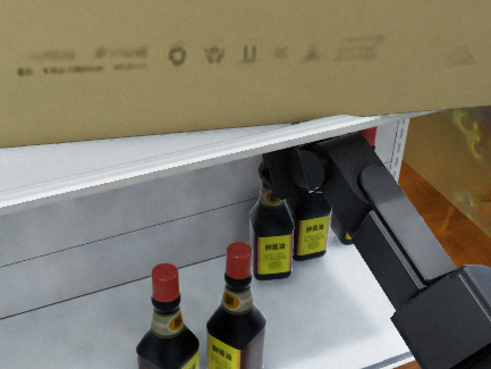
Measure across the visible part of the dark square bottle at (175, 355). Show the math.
Physical span ≈ 7.3 cm
Edges: (137, 355), (198, 355)
Span in pixels = 198 - 137 = 61 px
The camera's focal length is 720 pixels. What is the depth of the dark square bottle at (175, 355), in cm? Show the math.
Depth = focal length * physical span / span in pixels = 720 * 7.3 / 61 = 86.2 cm
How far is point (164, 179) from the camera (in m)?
1.01
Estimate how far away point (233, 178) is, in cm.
106.8
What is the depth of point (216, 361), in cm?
90.9
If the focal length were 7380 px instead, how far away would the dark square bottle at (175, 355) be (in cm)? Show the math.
Depth = focal length * physical span / span in pixels = 7380 * 7.3 / 61 = 883.2 cm
